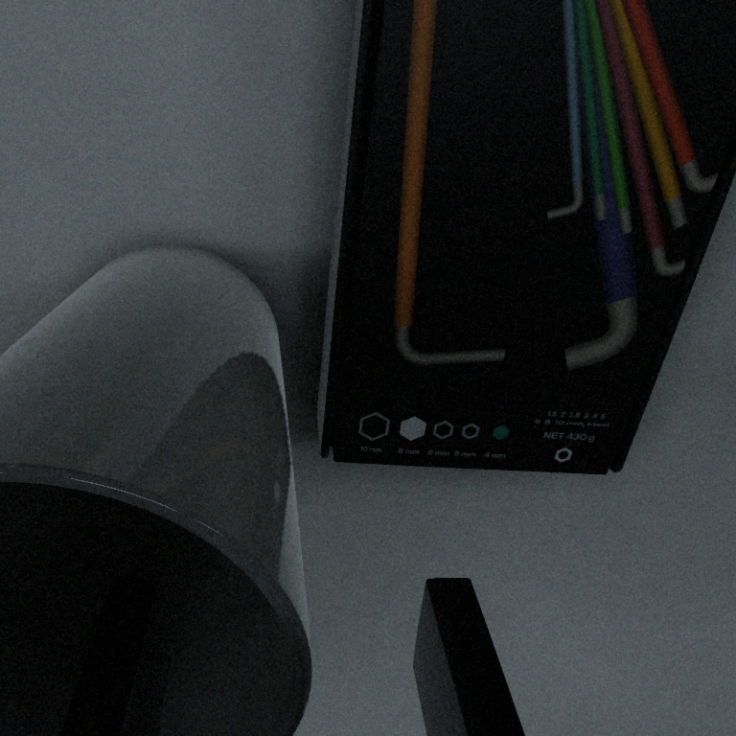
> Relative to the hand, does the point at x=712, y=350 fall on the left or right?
Hmm, right.
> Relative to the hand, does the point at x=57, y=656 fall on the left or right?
Hmm, left.
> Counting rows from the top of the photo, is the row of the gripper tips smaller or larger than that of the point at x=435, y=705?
The row number is smaller for the gripper tips.
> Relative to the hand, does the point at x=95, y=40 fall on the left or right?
Hmm, left.
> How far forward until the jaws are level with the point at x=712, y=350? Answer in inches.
Something like 4.7 in.
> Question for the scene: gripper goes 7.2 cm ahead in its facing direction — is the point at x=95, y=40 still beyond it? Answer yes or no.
yes
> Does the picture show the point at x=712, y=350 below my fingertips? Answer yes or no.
No.
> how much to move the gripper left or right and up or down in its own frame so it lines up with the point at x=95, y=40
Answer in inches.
Shift 2.1 in left and 3.2 in up.
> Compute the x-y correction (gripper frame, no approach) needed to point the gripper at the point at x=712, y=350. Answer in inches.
You'd move 5.7 in right and 0.5 in down.
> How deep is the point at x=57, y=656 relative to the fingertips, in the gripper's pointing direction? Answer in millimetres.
Close to 22 mm.
